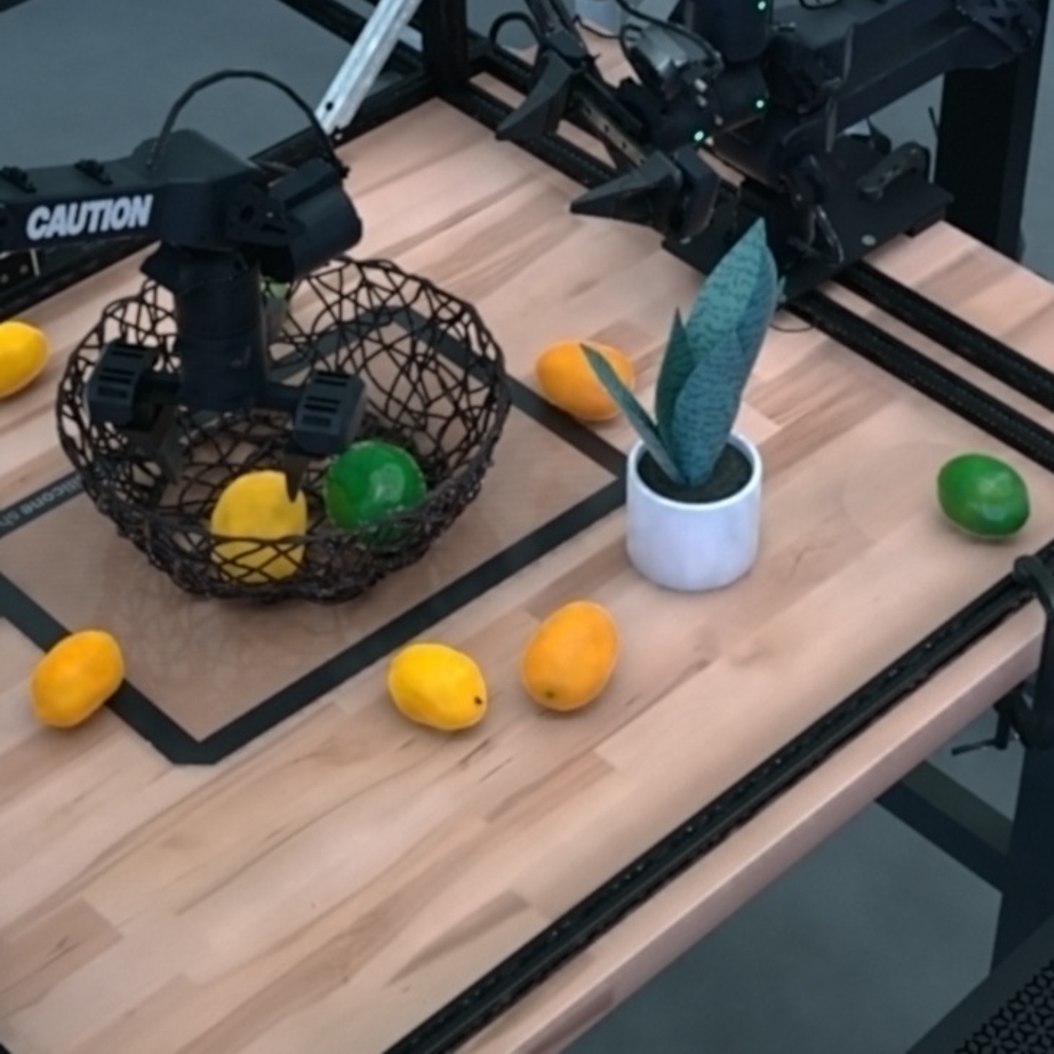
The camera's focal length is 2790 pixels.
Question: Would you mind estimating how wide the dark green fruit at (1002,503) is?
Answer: 0.07 meters

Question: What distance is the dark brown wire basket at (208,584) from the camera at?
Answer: 1.87 meters

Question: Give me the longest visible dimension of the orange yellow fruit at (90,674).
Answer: 0.07 meters

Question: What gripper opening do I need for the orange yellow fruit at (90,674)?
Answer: 0.05 meters

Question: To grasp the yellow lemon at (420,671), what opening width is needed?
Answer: 0.06 meters

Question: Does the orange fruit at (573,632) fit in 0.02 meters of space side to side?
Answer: No

